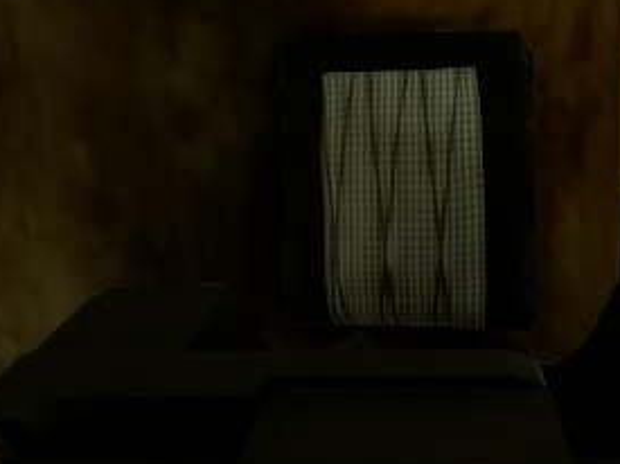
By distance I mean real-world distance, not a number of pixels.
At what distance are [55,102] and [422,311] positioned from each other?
6.80 inches

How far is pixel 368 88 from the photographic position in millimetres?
124

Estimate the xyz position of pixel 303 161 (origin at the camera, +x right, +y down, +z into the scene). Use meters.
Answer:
(0.000, -0.027, 0.135)

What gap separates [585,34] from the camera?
11.5 cm

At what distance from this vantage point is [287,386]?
4.4cm

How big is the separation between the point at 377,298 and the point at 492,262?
42mm

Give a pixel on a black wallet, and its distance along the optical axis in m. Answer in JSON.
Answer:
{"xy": [391, 237], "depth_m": 0.125}

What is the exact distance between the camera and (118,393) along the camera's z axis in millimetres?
47

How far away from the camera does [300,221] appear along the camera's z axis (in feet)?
0.455

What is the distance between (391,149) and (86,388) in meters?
0.097

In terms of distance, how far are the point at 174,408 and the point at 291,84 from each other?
11.3 cm

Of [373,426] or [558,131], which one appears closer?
[373,426]

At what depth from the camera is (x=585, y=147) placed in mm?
125

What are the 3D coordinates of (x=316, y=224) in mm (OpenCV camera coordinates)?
(5, -5, 137)

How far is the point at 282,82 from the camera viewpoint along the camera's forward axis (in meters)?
0.135

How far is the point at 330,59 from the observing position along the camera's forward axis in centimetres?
13.0

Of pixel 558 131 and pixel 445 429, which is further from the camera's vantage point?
pixel 558 131
